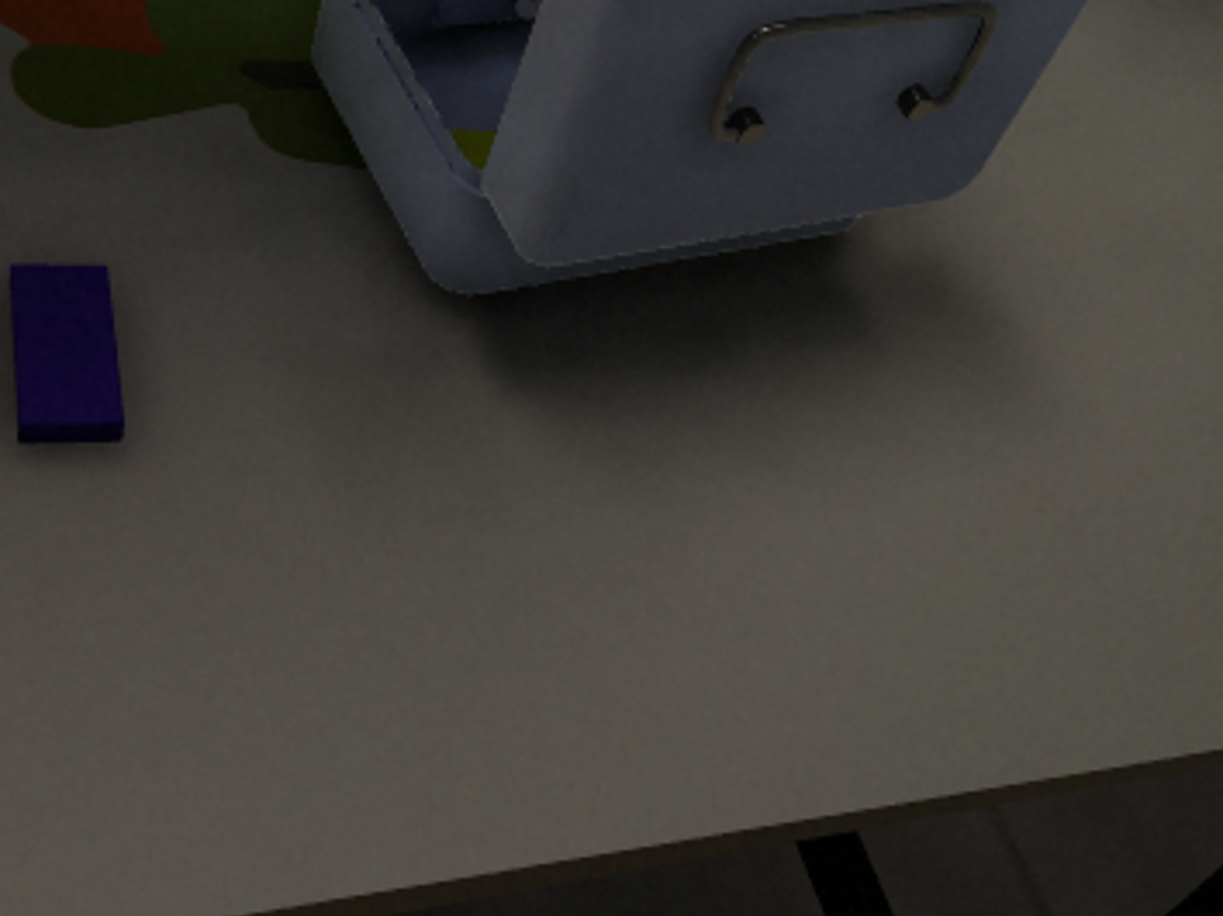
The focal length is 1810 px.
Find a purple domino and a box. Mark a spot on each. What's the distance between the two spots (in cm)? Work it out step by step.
Purple domino: pixel (67, 305), depth ≈ 38.2 cm
Box: pixel (606, 67), depth ≈ 33.6 cm
Gap across the image ≈ 12.0 cm
Depth gap = 38.2 − 33.6 = 4.6 cm
Distance = √(gap across the image² + depth gap²) = √(12.0² + 4.6²) = 12.9 cm
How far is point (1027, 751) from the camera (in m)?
0.377
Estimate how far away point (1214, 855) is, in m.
1.296
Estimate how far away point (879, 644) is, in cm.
38.6
